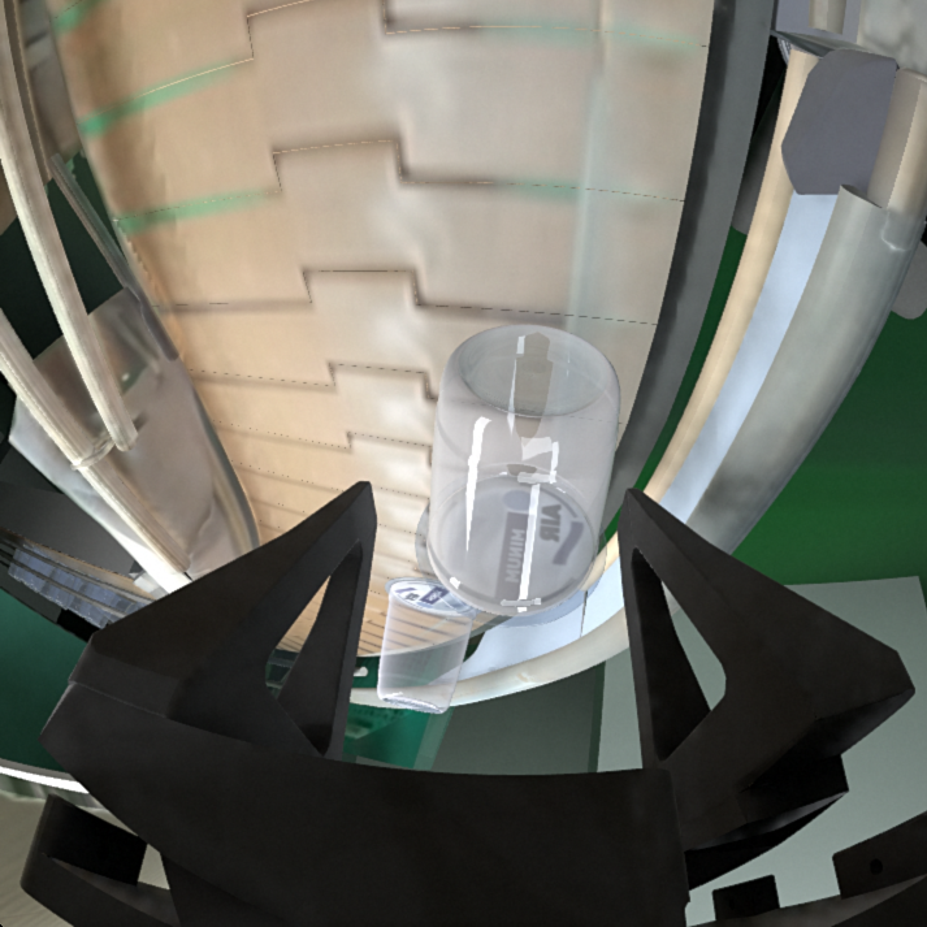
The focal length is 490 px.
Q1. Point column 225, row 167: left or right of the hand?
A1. Going by the photo, left.

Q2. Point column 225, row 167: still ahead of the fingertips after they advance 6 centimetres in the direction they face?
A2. No

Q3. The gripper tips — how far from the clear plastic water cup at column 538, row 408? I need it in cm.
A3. 2.6 centimetres in a straight line.

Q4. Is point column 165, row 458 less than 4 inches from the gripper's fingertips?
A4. No

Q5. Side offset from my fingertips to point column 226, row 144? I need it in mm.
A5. Something like 73 millimetres left.

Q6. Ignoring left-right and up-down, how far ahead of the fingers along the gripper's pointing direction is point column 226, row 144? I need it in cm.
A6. 3.7 centimetres along the approach axis.

